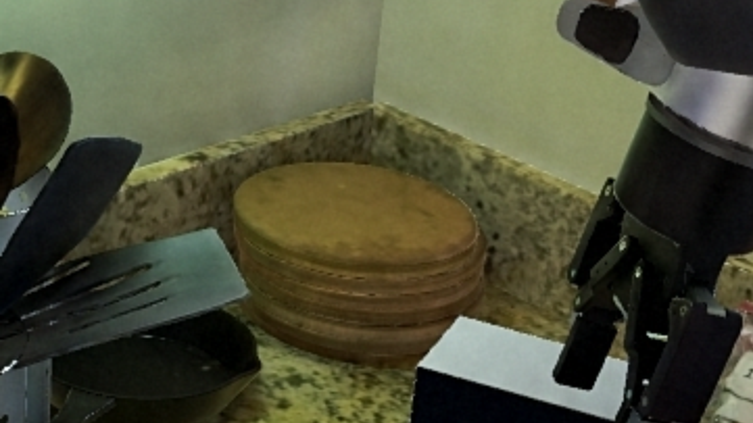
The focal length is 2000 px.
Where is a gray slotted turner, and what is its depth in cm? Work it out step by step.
Location: (203, 271)
Edges: (24, 320), (233, 258)
Apparent span = √((233 − 24)² + (320 − 258)²) = 218 px
Physical span ≈ 11.2 cm
Distance = focal length × physical span ÷ apparent span = 2000 × 11.2 ÷ 218 = 102.8 cm
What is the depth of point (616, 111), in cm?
146.7
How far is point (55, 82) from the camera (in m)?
1.208
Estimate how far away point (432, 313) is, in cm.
142.3
